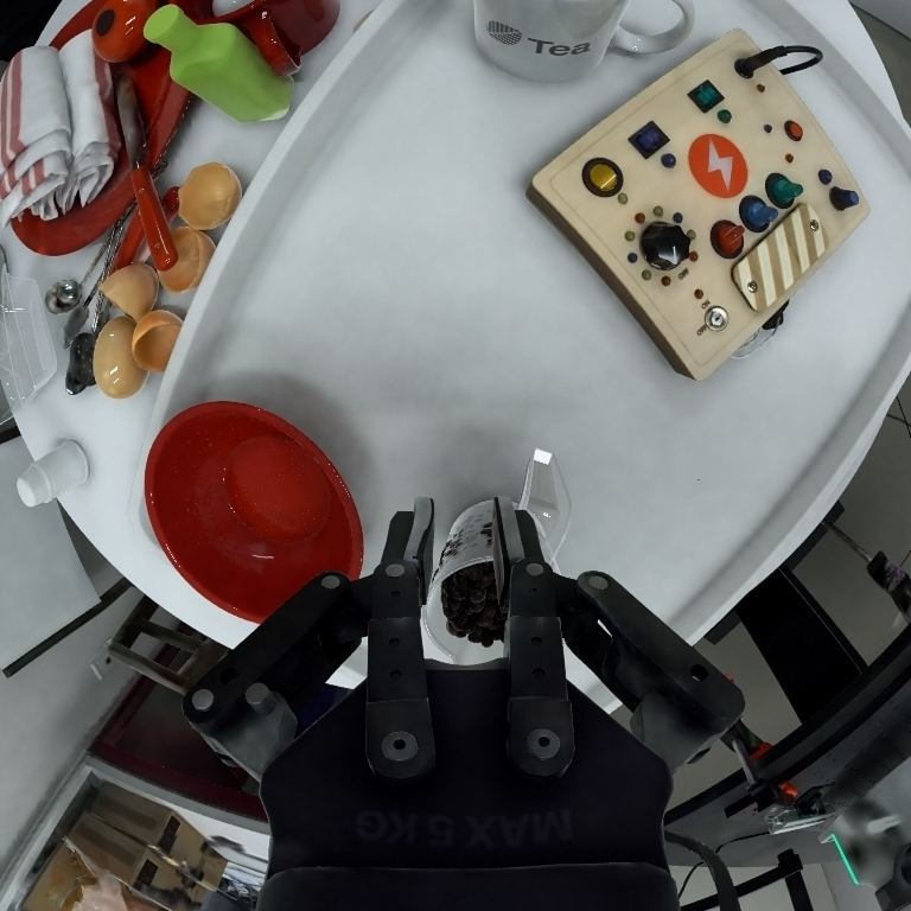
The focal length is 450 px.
**Question:** Does the robot need to move its hand up or down, as its camera sees things, to point at the wooden switch board toy at x=706, y=189?
[A] up
[B] down
**Answer:** [A] up

**Question:** What is the depth value of the turner at x=76, y=320?
[A] 8.8 centimeters
[B] 27.7 centimeters
[C] 15.6 centimeters
**Answer:** [B] 27.7 centimeters

**Question:** For alignment with the red bowl at x=203, y=488, what lateral step should the arm take?
[A] right by 19.2 centimeters
[B] left by 19.2 centimeters
**Answer:** [B] left by 19.2 centimeters

**Question:** What direction, left or right, puts the gripper in line with the green bottle at x=206, y=67?
[A] right
[B] left
**Answer:** [B] left

